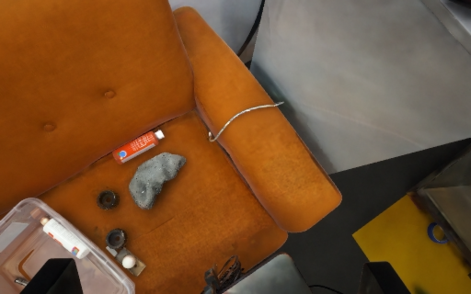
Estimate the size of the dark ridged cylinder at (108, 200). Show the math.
Physical size ≈ 6.0 cm
Edge pixels: (108, 190), (108, 210)
Size in pixels = 210 - 190 = 20 px
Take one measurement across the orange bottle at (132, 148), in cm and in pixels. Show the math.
Physical size ≈ 14.2 cm
Edge pixels: (114, 158), (156, 136)
Size in pixels = sqrt((156 - 114)^2 + (158 - 136)^2) = 47 px
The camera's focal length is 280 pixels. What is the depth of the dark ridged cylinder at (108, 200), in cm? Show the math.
Distance from the camera = focal length * physical size / size in pixels = 280 * 6.0 / 20 = 84.0 cm
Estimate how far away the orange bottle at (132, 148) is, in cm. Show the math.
Distance from the camera = focal length * physical size / size in pixels = 280 * 14.2 / 47 = 84.6 cm
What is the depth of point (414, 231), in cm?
134.3
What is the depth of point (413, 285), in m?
1.296
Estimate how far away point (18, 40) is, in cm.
57.5
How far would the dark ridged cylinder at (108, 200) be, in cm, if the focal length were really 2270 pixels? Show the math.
Distance from the camera = focal length * physical size / size in pixels = 2270 * 6.0 / 20 = 681.0 cm
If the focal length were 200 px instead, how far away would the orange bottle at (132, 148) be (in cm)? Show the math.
Distance from the camera = focal length * physical size / size in pixels = 200 * 14.2 / 47 = 60.4 cm
